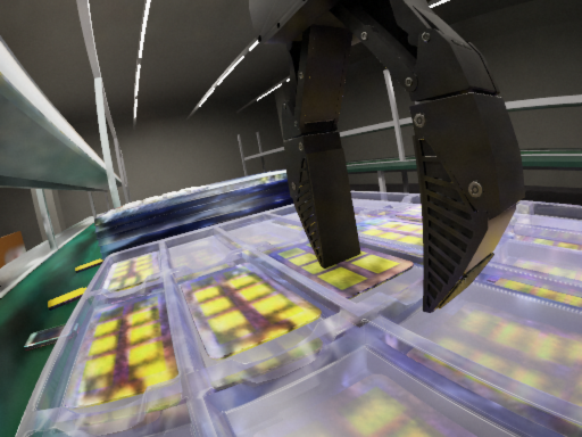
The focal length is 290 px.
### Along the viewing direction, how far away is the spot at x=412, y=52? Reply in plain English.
Depth: 85 millimeters.

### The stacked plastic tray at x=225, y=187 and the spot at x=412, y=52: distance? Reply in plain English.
Roughly 539 millimeters.

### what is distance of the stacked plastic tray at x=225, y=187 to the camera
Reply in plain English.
593 millimeters from the camera.

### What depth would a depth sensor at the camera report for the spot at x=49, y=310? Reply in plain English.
Somewhere near 425 millimeters.

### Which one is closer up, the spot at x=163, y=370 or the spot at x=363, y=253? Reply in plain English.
The closer one is the spot at x=163, y=370.

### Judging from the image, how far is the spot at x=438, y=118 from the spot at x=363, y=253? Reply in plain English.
The distance is about 112 millimeters.

